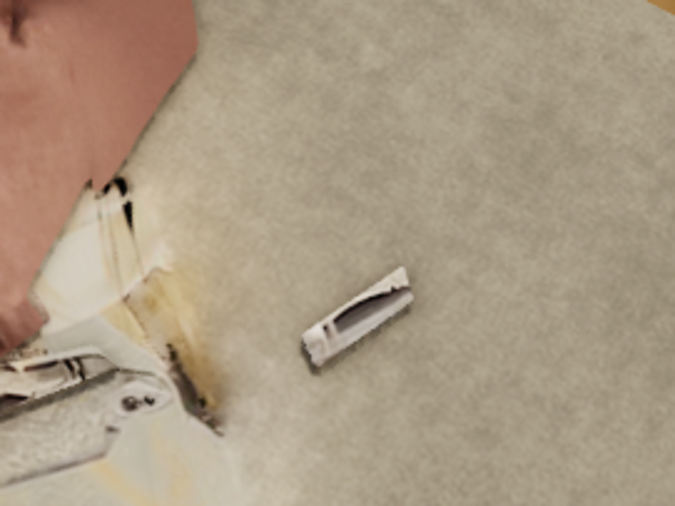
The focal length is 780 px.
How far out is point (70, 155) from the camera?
63.9 cm

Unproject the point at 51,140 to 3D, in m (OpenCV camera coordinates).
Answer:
(-0.199, -0.078, 0.637)

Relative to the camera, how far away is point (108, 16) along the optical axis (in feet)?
2.170

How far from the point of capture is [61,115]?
0.641 metres

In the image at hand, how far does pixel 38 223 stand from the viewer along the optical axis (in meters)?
0.628

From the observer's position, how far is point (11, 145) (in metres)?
0.630

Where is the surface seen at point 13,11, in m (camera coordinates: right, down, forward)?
(-0.227, -0.174, 0.659)

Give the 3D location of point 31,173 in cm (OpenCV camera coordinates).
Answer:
(-21.0, -5.4, 63.0)

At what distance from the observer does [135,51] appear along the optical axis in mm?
657

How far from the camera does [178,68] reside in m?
0.658

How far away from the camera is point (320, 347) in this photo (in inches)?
23.29

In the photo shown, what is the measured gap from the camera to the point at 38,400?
604 mm
